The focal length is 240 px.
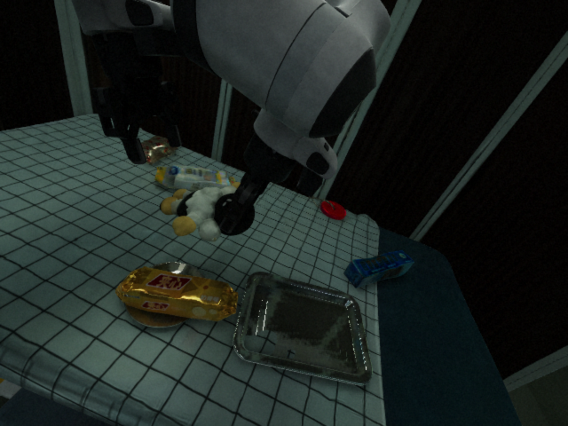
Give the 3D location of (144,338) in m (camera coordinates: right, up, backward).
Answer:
(-0.215, -0.193, -0.370)

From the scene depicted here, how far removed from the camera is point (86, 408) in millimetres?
309

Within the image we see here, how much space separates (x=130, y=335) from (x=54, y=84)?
3.276ft

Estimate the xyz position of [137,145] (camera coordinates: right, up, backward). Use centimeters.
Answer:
(-21.2, 9.8, -34.8)

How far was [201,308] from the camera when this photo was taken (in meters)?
0.385

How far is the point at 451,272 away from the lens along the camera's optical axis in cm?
76.1

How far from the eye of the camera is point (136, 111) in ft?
1.104

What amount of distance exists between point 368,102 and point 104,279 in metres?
0.782

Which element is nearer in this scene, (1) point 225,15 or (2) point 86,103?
(1) point 225,15

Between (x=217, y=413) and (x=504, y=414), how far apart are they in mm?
522

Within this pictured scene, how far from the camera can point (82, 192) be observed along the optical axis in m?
0.566

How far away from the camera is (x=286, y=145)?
0.304m

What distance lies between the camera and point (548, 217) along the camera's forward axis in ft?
2.512

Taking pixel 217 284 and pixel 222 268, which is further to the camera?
pixel 222 268

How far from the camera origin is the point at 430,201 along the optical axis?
0.917 m

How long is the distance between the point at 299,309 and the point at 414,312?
29.9 centimetres

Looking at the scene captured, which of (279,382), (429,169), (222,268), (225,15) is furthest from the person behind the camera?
(429,169)
